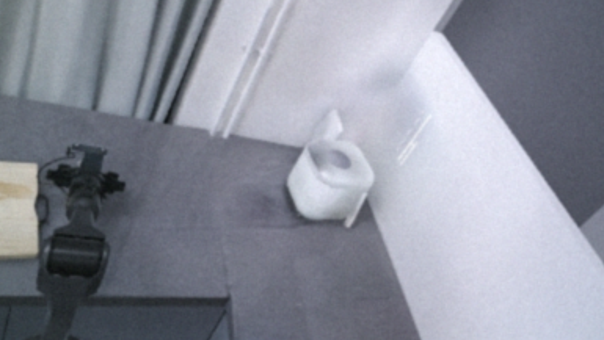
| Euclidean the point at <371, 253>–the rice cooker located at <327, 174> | 0.32 m |
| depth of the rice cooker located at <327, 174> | 1.58 m |
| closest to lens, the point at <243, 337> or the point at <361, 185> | the point at <243, 337> |
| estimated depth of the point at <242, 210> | 1.62 m |
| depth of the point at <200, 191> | 1.61 m |
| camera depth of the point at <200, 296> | 1.37 m |
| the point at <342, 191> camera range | 1.62 m |
